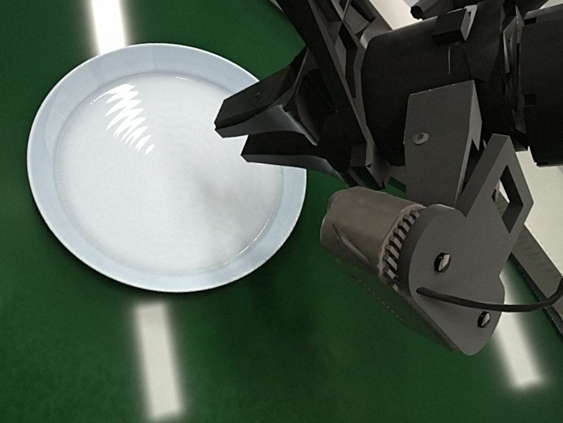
Q: How far away does the light blue plate at pixel (139, 180) sit from the point where this was shot? Give it in cm. Just the number.
A: 31.2
Q: What's the depth to the surface at (211, 65)? Give it in cm. Just the number.
A: 34.8
Q: When you look at this photo, can you tell me which of the two, the surface at (256, 362) or the surface at (562, 124), is positioned farther away from the camera that took it?
A: surface at (256, 362)
Q: Estimate how far from the lens the surface at (308, 319) is. Give it in cm. Just the number.
A: 32.0
